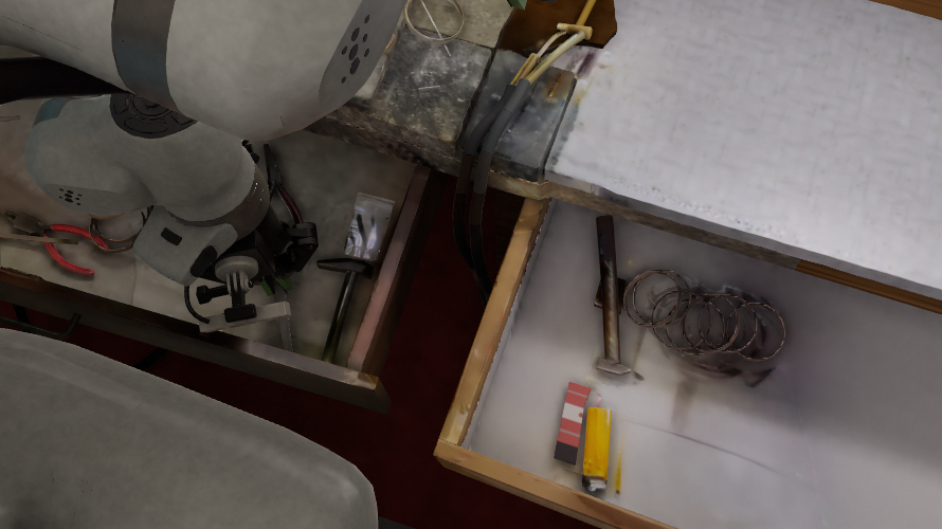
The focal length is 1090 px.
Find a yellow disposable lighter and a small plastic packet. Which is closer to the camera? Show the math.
Yellow disposable lighter: pixel (595, 435), depth: about 110.0 cm
Small plastic packet: pixel (362, 225), depth: about 123.2 cm
Compare the depths: 110.0 < 123.2
Answer: yellow disposable lighter
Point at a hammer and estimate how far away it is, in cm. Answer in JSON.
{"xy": [357, 270], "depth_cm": 120.0}
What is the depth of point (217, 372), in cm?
190.5
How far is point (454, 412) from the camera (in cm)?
104.6
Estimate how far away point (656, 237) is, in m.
1.178
